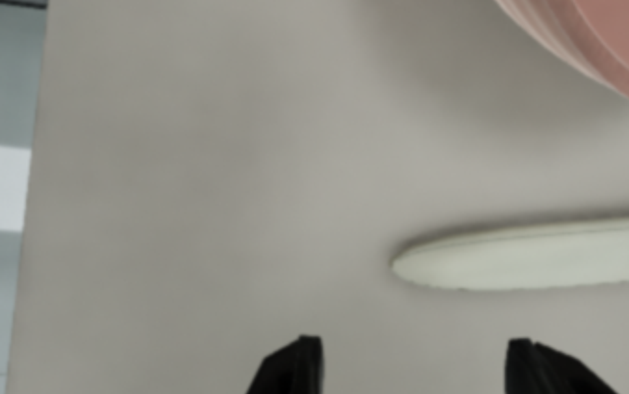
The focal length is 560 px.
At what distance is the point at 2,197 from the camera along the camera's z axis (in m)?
0.91

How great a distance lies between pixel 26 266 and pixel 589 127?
180 mm

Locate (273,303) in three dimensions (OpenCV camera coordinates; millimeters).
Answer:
(-13, 33, 177)

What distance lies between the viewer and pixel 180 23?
0.14 m

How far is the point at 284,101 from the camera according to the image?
5.96 inches

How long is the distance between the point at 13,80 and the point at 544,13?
3.007ft

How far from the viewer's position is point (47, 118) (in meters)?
0.13

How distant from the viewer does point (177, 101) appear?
14.2 centimetres

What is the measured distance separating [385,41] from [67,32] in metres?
0.08

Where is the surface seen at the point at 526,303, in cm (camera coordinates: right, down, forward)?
(8.1, 4.1, 21.4)

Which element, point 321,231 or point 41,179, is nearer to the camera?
point 41,179

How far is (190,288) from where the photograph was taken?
0.542 ft

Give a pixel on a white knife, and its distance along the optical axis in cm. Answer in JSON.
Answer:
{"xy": [520, 259], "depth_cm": 19.3}

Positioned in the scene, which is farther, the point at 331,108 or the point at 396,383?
the point at 396,383

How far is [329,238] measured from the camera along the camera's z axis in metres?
0.17

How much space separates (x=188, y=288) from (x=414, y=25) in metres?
0.10

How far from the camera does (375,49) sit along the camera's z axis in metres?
0.15

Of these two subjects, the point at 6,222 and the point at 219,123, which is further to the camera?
the point at 6,222
